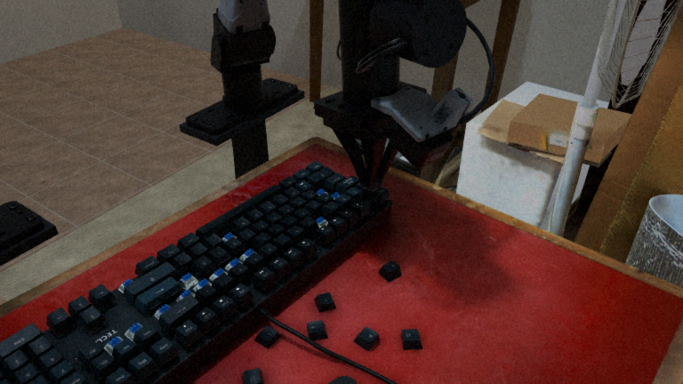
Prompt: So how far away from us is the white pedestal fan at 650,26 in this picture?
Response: 39.3 inches

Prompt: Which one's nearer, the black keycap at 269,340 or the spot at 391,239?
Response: the black keycap at 269,340

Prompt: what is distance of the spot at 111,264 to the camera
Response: 22.5 inches

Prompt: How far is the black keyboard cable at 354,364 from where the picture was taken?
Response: 18.1 inches

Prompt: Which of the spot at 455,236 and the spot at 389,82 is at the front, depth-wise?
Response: the spot at 389,82

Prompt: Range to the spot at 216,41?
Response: 29.8 inches

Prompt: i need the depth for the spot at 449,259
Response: 22.7 inches

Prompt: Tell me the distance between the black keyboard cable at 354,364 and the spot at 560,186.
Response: 37.1 inches

